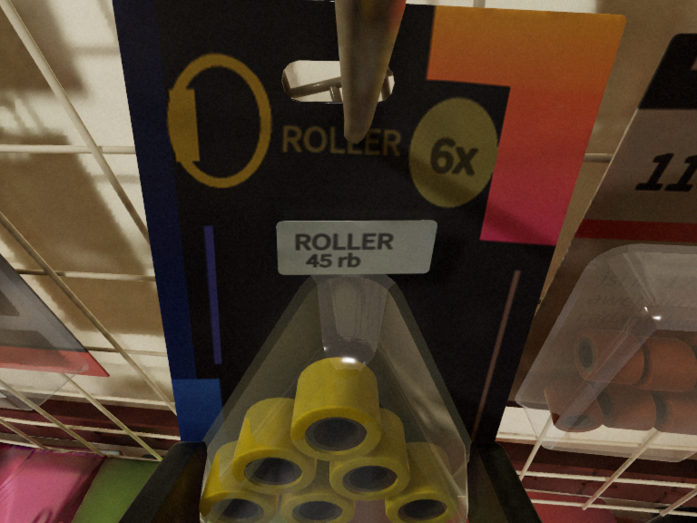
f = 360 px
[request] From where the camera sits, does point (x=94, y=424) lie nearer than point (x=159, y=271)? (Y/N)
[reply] N.
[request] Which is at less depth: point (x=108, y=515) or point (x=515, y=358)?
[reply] Point (x=515, y=358).
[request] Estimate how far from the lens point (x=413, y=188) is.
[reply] 6.1cm.
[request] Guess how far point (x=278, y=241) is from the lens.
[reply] 6.3cm.
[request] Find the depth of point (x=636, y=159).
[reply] 7.4cm.
